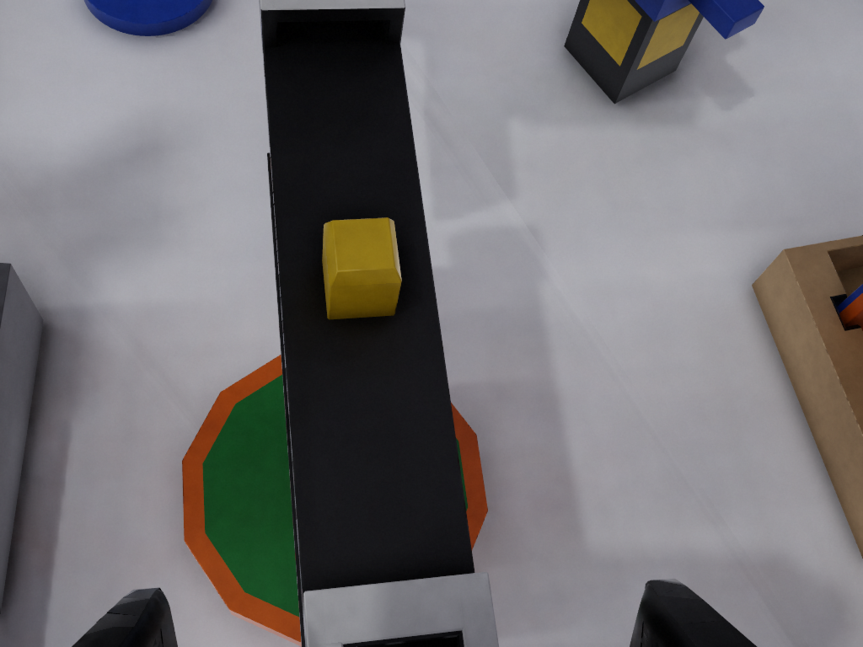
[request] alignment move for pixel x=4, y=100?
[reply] 6.2 inches left / 1.5 inches up
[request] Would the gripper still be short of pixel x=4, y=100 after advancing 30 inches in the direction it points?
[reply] nope
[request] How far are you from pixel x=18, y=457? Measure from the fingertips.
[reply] approx. 10.1 inches
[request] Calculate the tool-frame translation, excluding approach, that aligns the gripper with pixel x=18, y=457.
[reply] 5.1 inches left / 2.8 inches down
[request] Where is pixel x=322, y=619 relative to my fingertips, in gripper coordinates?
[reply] 0.5 inches left / 0.5 inches down / 1.0 inches forward
